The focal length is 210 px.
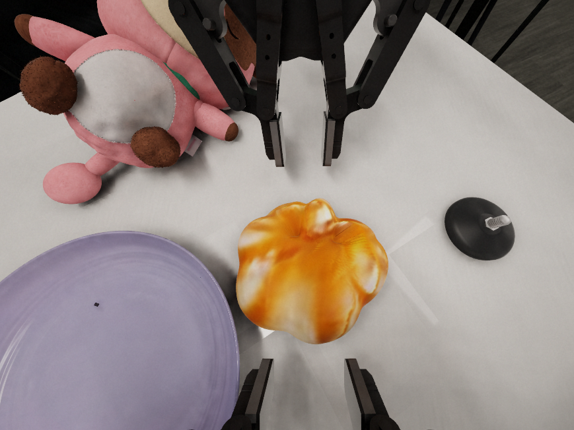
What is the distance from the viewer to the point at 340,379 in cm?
15.4

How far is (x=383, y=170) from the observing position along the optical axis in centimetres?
19.6

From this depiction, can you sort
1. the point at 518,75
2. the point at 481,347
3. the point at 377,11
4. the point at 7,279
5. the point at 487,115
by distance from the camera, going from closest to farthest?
the point at 377,11 → the point at 481,347 → the point at 7,279 → the point at 487,115 → the point at 518,75

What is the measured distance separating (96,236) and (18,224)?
110 mm

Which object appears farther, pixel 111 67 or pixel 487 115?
pixel 487 115

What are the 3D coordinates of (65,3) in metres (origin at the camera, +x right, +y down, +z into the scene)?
(-0.450, -0.440, 0.457)

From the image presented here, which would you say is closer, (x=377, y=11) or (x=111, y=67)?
(x=377, y=11)

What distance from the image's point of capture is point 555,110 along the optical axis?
7.66 inches

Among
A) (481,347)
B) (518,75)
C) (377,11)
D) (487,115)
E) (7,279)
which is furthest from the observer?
(518,75)

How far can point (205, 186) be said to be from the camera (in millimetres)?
211

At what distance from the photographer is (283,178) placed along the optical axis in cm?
20.5

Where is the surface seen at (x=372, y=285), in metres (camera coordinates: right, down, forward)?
(0.057, 0.046, 0.133)

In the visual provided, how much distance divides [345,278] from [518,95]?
298 millimetres

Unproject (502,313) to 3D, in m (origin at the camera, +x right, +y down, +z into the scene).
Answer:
(0.172, 0.078, 0.152)

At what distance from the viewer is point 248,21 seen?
0.107m

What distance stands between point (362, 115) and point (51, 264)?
11.90 inches

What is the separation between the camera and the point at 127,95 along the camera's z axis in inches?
6.05

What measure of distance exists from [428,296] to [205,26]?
235 millimetres

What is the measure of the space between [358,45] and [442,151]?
0.573 ft

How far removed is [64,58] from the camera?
0.565 feet

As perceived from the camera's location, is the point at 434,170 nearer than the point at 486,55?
Yes

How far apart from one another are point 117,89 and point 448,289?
11.35 inches

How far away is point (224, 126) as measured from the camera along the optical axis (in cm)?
20.4
